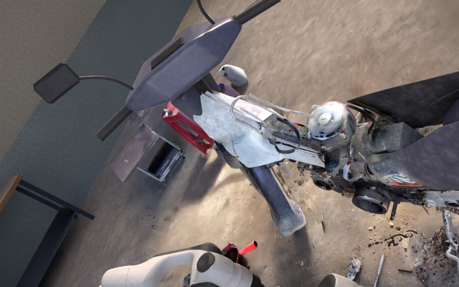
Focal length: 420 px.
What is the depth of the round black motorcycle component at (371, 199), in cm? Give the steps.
Physical size ≈ 10.6 cm
Opposite edges: (354, 193), (389, 205)
Size in pixels = √((389 - 354)² + (205 - 193)²) = 37 px
Distance = focal length × physical size / size in pixels = 420 × 10.6 / 37 = 120.3 cm
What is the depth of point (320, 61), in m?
2.53
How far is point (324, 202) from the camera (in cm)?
187.4
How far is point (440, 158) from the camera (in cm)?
93.8
